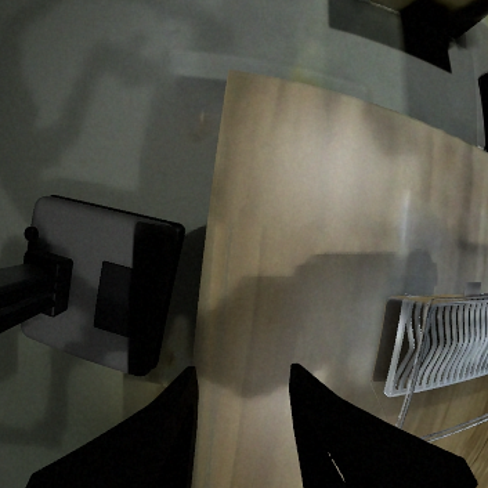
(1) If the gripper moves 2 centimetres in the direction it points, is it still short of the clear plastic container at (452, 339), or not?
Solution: yes
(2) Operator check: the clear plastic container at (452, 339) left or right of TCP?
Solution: right
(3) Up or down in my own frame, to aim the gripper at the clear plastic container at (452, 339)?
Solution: down
